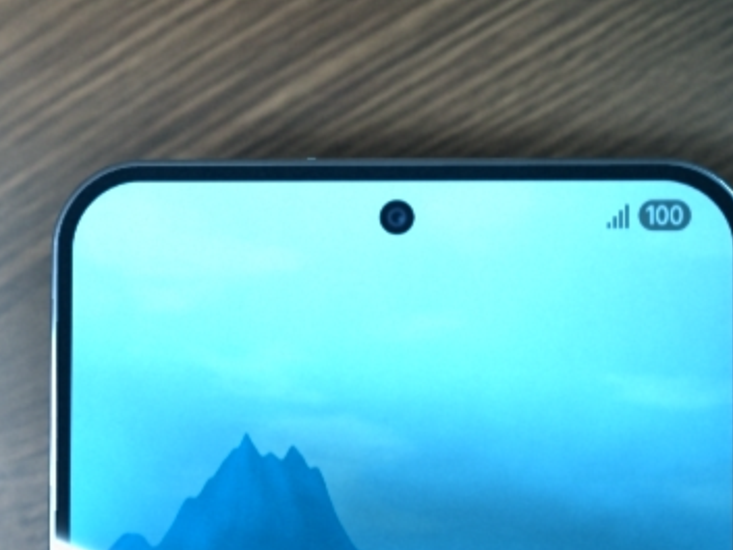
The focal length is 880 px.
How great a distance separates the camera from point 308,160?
0.088 m

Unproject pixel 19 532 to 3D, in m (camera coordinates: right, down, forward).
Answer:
(-0.047, 0.035, 0.118)

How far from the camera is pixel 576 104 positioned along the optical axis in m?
0.114

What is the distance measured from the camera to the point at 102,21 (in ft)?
0.375

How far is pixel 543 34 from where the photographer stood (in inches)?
4.49

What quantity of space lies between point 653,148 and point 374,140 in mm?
36

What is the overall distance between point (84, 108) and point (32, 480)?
5.0 cm

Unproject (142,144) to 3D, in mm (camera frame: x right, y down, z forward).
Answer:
(-29, -17, 115)

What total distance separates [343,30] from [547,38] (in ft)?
0.086

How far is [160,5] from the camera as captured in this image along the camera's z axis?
0.114m

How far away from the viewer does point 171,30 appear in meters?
0.114

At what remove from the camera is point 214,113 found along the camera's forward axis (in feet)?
0.376

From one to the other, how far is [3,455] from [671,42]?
0.340 ft

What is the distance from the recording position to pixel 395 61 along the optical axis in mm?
114

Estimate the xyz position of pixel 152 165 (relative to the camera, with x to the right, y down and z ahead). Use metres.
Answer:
(-0.022, -0.011, 0.089)

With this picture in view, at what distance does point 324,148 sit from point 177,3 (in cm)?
2.7

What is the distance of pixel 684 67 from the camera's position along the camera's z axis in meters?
0.114
